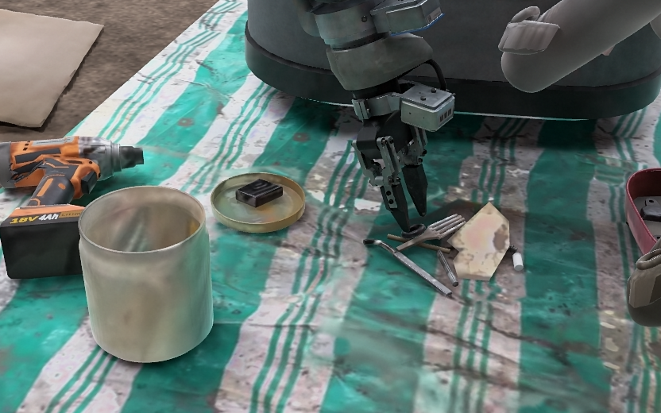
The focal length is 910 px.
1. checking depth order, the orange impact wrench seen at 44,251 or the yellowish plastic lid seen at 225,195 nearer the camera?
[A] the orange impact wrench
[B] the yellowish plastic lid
A
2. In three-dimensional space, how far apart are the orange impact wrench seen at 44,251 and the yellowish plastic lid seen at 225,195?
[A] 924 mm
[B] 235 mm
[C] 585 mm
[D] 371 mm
B
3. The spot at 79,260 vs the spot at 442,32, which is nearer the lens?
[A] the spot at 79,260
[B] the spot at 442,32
A
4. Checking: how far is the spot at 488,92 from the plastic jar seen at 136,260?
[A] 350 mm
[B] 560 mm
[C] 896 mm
B
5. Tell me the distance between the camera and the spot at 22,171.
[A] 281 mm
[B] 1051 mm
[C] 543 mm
B
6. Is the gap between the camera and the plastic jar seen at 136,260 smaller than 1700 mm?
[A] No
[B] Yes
B
